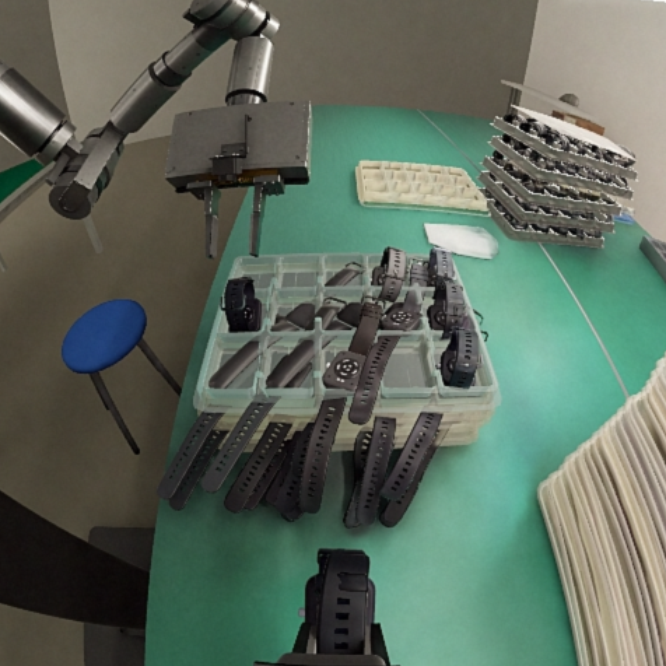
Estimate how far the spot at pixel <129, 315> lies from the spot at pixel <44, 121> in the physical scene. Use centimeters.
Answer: roughly 76.9 centimetres
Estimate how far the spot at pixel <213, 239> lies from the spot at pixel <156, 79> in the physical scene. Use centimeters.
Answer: roughly 27.5 centimetres
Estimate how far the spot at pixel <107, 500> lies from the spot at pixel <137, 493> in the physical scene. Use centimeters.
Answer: roughly 12.7 centimetres
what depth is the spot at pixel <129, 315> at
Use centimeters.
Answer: roughly 104.7 centimetres
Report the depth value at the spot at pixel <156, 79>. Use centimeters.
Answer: roughly 38.8 centimetres
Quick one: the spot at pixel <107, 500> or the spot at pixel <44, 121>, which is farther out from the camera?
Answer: the spot at pixel <107, 500>
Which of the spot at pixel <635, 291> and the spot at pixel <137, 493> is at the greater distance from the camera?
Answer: the spot at pixel <137, 493>
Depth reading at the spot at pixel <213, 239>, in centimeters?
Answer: roughly 36.4 centimetres
